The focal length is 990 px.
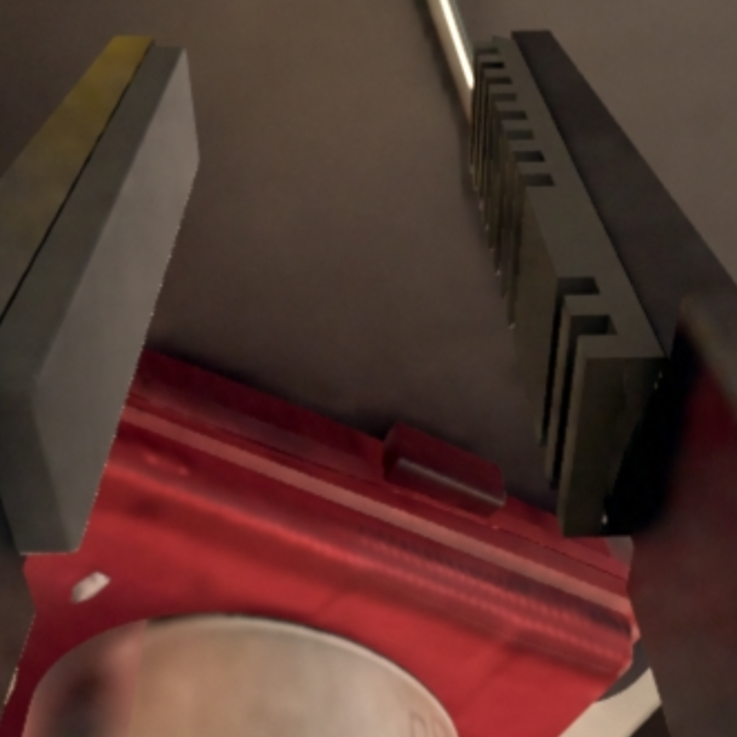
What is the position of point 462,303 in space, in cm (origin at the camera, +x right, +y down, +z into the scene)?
(2.1, -1.4, 21.5)

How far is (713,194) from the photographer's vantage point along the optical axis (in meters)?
0.199

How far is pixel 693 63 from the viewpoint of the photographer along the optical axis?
0.605 feet

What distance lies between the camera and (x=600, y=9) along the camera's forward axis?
179 mm

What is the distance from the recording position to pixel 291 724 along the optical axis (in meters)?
0.190

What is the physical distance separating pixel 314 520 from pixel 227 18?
0.098 m

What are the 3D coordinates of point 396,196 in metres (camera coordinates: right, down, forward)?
(0.006, -0.035, 0.201)

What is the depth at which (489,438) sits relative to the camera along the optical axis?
236mm

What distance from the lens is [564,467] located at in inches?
2.09

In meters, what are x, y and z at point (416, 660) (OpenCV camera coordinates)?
(0.011, 0.065, 0.218)

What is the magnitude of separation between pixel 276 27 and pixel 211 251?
4.9 centimetres

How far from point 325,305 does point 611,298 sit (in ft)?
0.541

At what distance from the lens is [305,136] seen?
0.194 metres

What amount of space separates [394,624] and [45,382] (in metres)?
0.172

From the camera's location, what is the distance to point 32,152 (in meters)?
0.069

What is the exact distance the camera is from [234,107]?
19.1cm
